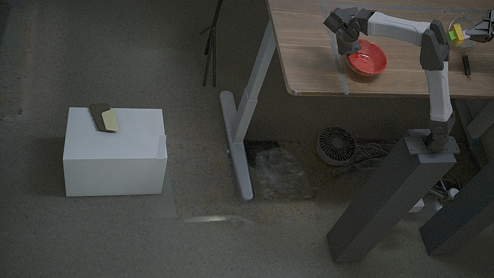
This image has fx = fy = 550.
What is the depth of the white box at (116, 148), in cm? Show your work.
Real span ≈ 41.3 cm
Edges: (63, 150), (166, 147)
Span in the image = √((166 - 63)² + (150 - 147)²) = 103 px
Depth = focal length · real span / span in the image = 550 · 41.3 / 103 = 220.5 cm
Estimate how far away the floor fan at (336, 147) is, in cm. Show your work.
Real span ≈ 21.3 cm
Edges: (336, 126), (336, 165)
Span in the image = 165 - 126 = 39 px
Depth = focal length · real span / span in the image = 550 · 21.3 / 39 = 300.4 cm
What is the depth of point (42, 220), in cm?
236.3
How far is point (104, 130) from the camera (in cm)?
230.0
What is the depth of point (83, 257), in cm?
230.9
